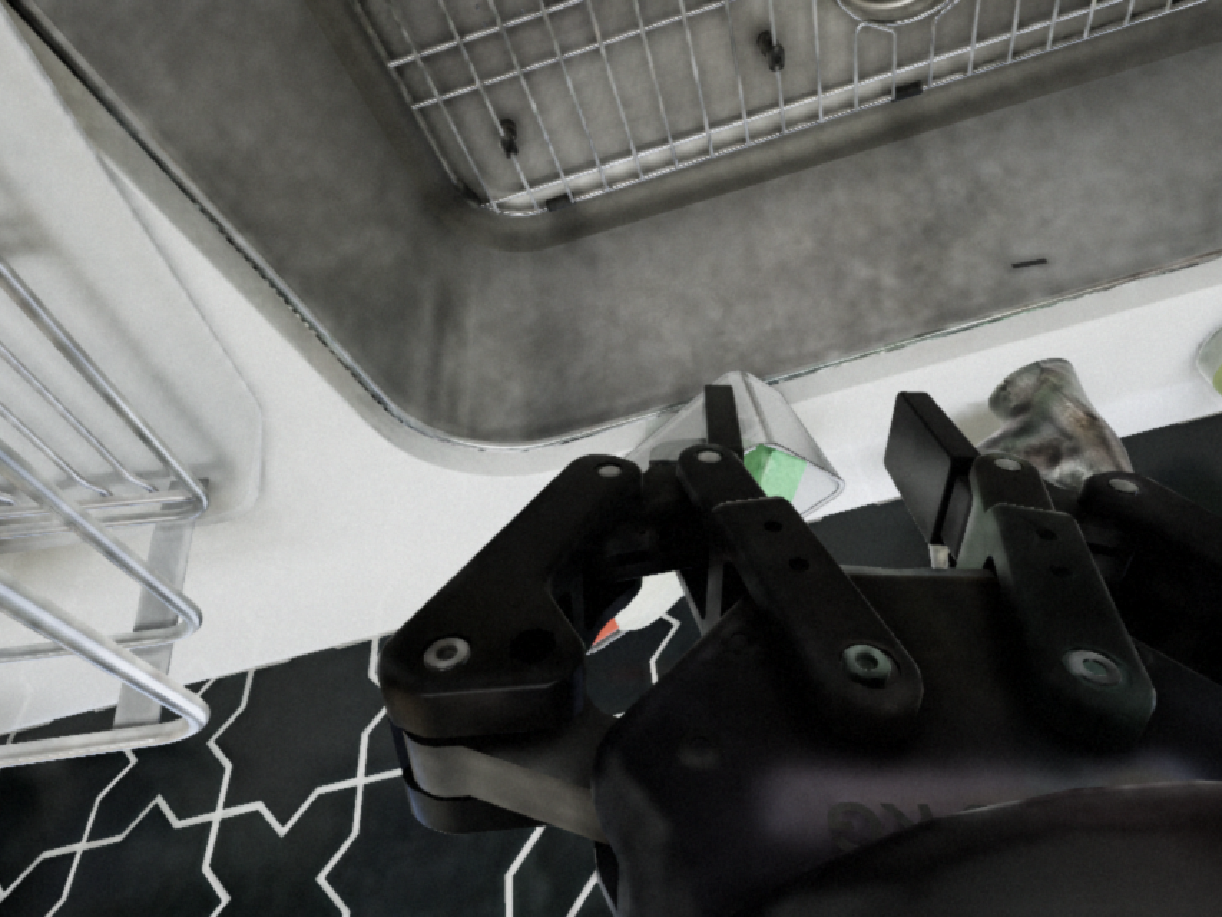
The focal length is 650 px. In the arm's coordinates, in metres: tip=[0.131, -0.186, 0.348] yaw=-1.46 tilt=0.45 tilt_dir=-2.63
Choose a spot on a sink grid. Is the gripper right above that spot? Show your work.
Sink grid: pixel (768, 42)
Where the gripper would land: above the image
Gap right in the image ≈ 0.088 m
Gap up in the image ≈ -0.043 m
Image right, in the arm's axes = (cos(yaw), sin(yaw)) = (cos(-1.46), sin(-1.46)) = (0.111, -0.994)
Image up, in the arm's axes = (-sin(yaw), cos(yaw)) = (0.994, 0.111)
Move = gap right * image right + gap up * image up = 0.088 * (0.111, -0.994) + (-0.043) * (0.994, 0.111) = (-0.033, -0.092) m
New position = tip + move = (0.131, -0.186) + (-0.033, -0.092) = (0.098, -0.278) m
Length of the move = sqrt((-0.033)^2 + (-0.092)^2) = 0.098 m
Lined up (within 0.02 m)? 0.098 >= 0.02, so no
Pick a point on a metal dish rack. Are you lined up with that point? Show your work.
Metal dish rack: pixel (162, 611)
Where the gripper would land: above the image
Gap right in the image ≈ -0.259 m
Gap up in the image ≈ -0.160 m
Image right, in the arm's axes = (cos(yaw), sin(yaw)) = (cos(-1.46), sin(-1.46)) = (0.111, -0.994)
Image up, in the arm's axes = (-sin(yaw), cos(yaw)) = (0.994, 0.111)
Move = gap right * image right + gap up * image up = -0.259 * (0.111, -0.994) + (-0.160) * (0.994, 0.111) = (-0.188, 0.240) m
New position = tip + move = (0.131, -0.186) + (-0.188, 0.240) = (-0.057, 0.054) m
Length of the move = sqrt((-0.188)^2 + 0.240^2) = 0.305 m
Lined up (within 0.02 m)? 0.305 >= 0.02, so no
